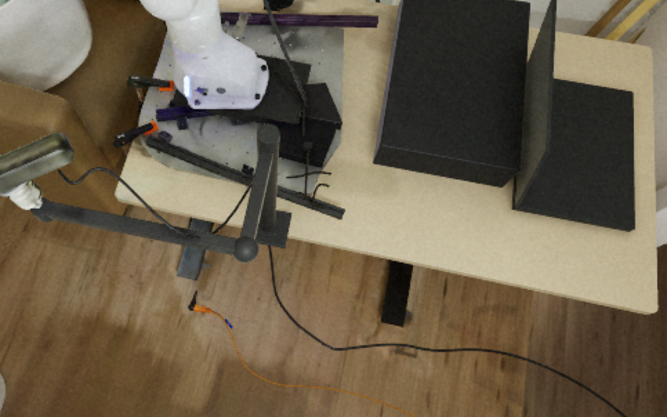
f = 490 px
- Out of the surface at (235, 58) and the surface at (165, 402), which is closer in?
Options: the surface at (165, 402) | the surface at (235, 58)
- the surface at (235, 58)
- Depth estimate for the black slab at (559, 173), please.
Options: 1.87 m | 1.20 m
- 1.20 m
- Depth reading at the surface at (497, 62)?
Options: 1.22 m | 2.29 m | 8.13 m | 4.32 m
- 1.22 m
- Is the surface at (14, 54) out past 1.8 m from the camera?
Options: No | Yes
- No
